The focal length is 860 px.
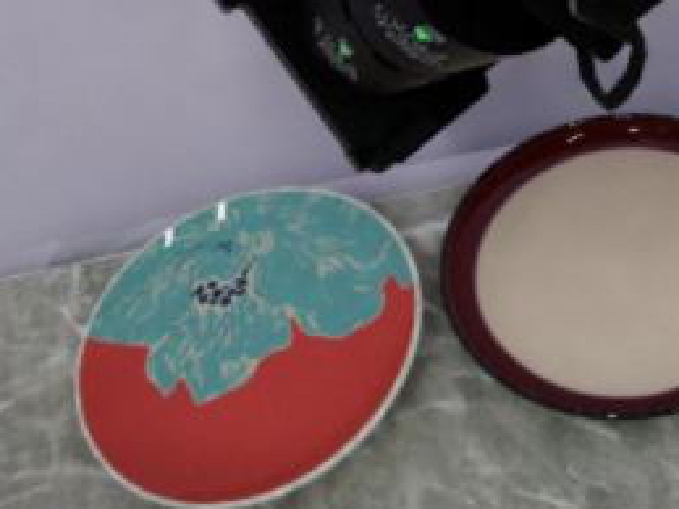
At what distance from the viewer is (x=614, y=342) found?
0.431 metres

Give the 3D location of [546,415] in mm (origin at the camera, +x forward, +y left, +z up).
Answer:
(427, -104, -84)

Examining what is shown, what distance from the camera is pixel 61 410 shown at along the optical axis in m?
0.532

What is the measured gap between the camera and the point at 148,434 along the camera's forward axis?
0.483 metres

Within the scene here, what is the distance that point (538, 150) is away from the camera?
0.517 meters

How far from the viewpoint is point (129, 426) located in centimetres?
48.7

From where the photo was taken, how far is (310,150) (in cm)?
60.6

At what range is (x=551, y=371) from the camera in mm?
433

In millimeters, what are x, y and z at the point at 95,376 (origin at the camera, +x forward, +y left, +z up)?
(508, 150, -74)

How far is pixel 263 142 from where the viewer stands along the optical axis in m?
0.599
